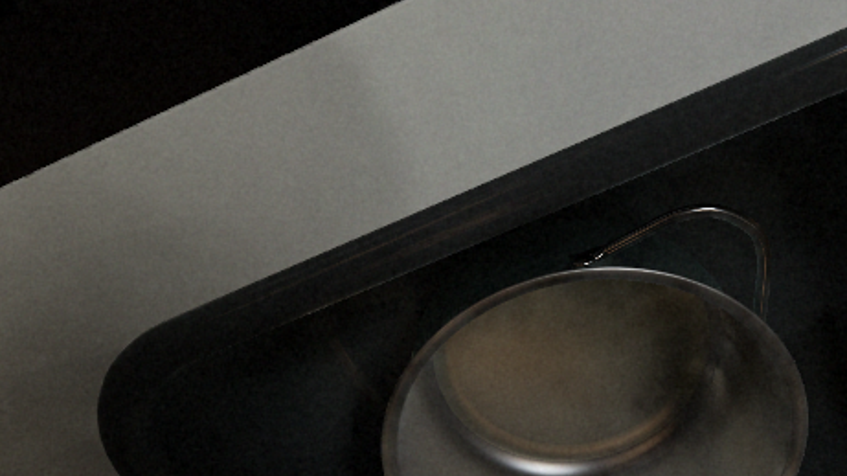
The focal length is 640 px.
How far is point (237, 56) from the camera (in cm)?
66.5
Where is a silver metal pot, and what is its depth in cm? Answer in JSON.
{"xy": [533, 414], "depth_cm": 23.9}
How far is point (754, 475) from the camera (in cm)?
19.9
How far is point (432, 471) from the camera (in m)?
0.21
